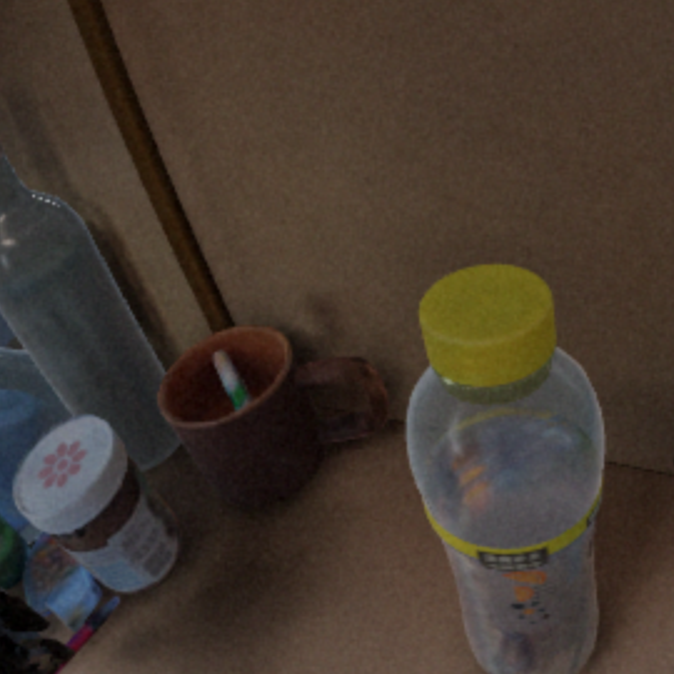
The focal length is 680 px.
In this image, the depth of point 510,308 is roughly 7.5 inches.
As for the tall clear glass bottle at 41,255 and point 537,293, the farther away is the tall clear glass bottle at 41,255.
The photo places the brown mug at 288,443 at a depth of 17.4 inches.
